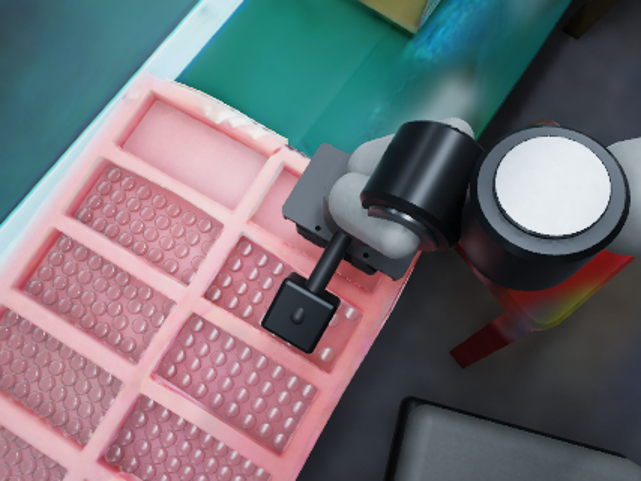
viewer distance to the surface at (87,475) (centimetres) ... 42
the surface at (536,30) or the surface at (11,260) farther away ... surface at (536,30)
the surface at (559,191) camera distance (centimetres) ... 21
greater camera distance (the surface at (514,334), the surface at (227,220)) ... surface at (514,334)
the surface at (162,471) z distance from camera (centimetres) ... 44
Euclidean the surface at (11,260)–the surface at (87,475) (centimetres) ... 20
